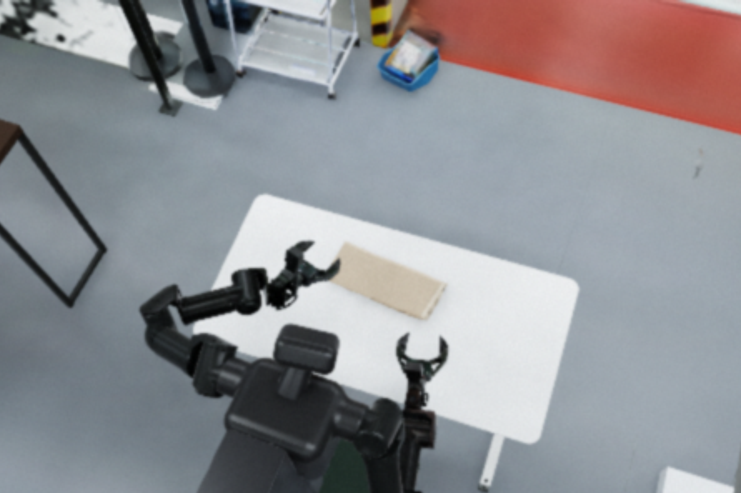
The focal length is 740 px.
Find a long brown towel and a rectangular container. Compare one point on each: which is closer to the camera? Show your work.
Long brown towel: pixel (397, 292), depth ~ 246.8 cm
Rectangular container: pixel (425, 57), depth ~ 384.6 cm
Depths: 246.8 < 384.6
Closer to the camera: long brown towel
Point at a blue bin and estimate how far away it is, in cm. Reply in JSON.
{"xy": [427, 77], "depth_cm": 386.6}
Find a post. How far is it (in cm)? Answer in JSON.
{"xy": [195, 29], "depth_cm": 367.9}
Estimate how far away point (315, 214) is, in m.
2.649
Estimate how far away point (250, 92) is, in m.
3.933
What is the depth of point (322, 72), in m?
3.859
